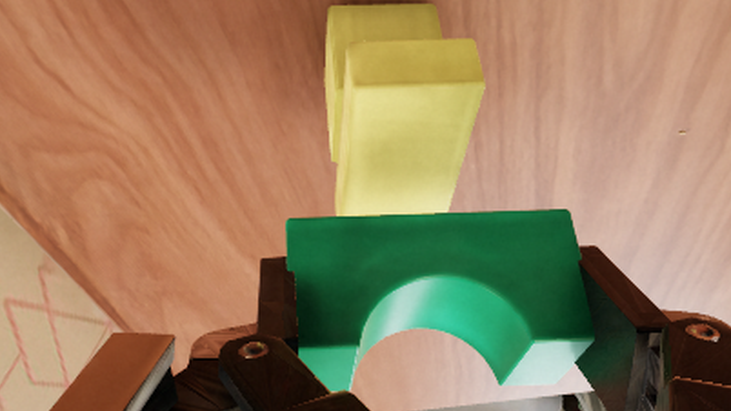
Query: Out of the yellow block seen at (408, 166) and pixel (50, 339), which is closer in?
Result: It's the yellow block seen at (408, 166).
Query: How far is the green arch block seen at (419, 259) from me, looking through this camera?
Result: The camera is 6.2 in from the green arch block seen at (419, 259).
Query: Quick sanity check: pixel (51, 251) more than 25 in out from the camera? (yes/no)
Result: no
